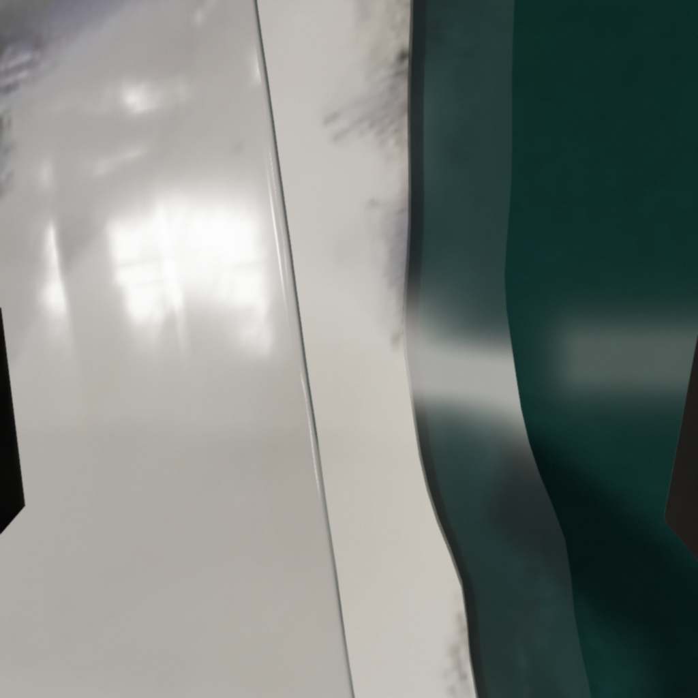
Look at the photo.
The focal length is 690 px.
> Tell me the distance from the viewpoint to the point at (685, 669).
Maybe 20.3 centimetres.
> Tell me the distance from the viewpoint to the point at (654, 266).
Maybe 20.6 centimetres.
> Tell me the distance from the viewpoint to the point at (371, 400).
Maybe 21.3 centimetres.
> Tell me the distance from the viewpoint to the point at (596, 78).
Maybe 21.1 centimetres.
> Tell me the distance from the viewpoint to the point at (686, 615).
Maybe 20.3 centimetres.
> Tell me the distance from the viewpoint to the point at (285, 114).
Maybe 21.3 centimetres.
